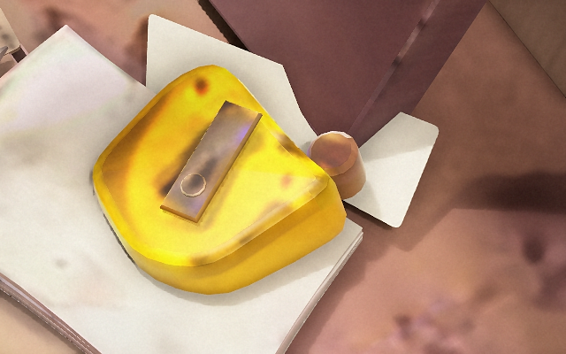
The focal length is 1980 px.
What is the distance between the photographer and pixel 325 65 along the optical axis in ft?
1.754

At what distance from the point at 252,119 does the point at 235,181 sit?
0.018 m

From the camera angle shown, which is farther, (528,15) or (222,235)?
(528,15)

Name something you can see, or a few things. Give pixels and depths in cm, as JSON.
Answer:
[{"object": "yellow tape measure", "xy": [240, 219], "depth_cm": 51.3}]

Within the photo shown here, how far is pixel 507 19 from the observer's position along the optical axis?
1.894 ft

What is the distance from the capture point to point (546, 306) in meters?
0.536

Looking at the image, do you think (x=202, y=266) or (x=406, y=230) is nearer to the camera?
(x=202, y=266)

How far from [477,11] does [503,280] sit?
0.250ft

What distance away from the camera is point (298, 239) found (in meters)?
0.522

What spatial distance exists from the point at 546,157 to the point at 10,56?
6.16 inches

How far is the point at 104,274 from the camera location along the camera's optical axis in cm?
52.4

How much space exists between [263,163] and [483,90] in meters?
0.082

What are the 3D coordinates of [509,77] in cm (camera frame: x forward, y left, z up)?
(57.1, -6.5, 2.9)

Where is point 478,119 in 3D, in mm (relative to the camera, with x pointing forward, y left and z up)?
(564, -56, 17)

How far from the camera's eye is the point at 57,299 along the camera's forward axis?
0.520 meters

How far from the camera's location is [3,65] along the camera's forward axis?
569mm

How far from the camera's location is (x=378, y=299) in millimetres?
536

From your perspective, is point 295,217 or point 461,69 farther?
point 461,69
